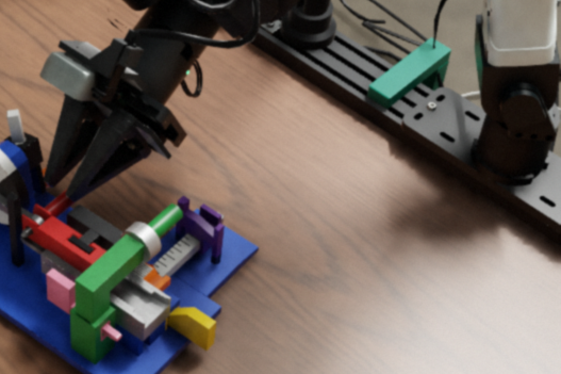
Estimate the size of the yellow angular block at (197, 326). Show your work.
Actual size ≈ 4.0 cm
Opposite edges: (173, 310), (214, 338)
Size in pixels = √((214 − 173)² + (338 − 310)²) = 50 px
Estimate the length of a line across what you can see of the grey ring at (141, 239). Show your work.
Actual size ≈ 3.0 cm
Opposite edges: (130, 226), (155, 254)
Size in pixels = √((155 − 130)² + (254 − 226)²) = 38 px
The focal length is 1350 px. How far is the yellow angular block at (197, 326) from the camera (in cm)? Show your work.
Depth = focal length × actual size ÷ size in pixels = 1350 × 4.0 ÷ 50 = 108.0 cm
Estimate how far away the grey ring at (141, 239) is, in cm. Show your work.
Depth = focal length × actual size ÷ size in pixels = 1350 × 3.0 ÷ 38 = 106.6 cm
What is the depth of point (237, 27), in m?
1.07
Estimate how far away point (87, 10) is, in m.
1.35
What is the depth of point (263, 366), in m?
1.10
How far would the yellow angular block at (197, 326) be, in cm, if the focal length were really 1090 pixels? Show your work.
Depth = focal length × actual size ÷ size in pixels = 1090 × 4.0 ÷ 50 = 87.2 cm
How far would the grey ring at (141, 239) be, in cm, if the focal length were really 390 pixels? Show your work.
Depth = focal length × actual size ÷ size in pixels = 390 × 3.0 ÷ 38 = 30.8 cm
